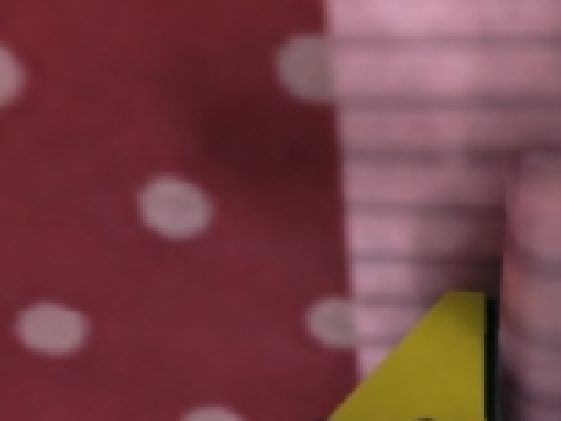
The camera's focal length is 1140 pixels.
Depth-wise, of the surface at <207, 298> and the surface at <422, 386>, the nearer is the surface at <422, 386>.
In camera coordinates, the surface at <177, 301> has a depth of 150 mm.
The distance from the camera to the surface at <323, 210> is 139 mm.
The segment joining the surface at <323, 210> and the surface at <4, 386> has a length of 50 mm.
As far as I can tell, the surface at <4, 386> is 158 mm from the camera.
